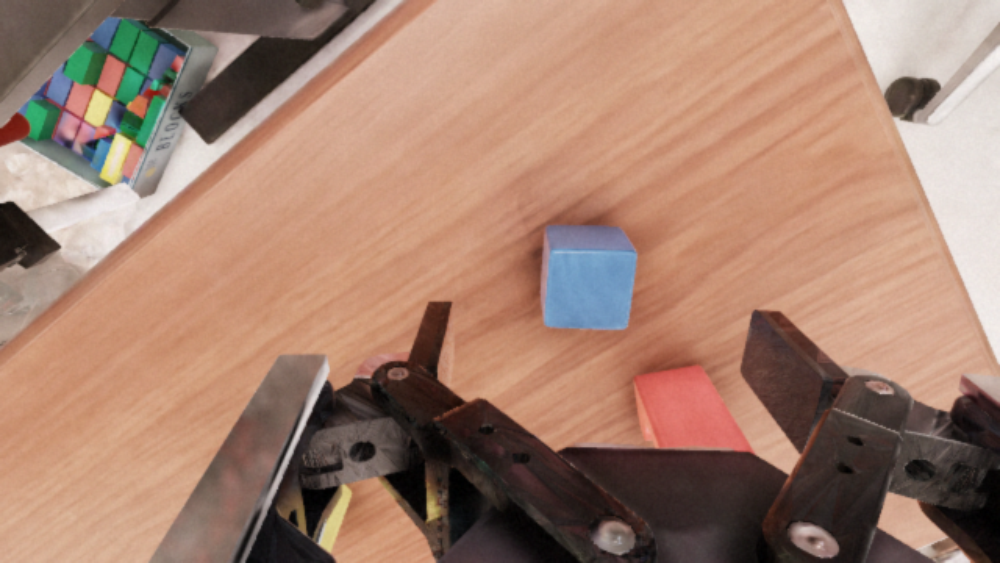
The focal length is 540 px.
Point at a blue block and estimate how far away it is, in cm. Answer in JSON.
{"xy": [596, 255], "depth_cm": 18.1}
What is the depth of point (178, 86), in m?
0.839
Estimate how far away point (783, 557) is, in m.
0.067
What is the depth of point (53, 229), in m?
0.376
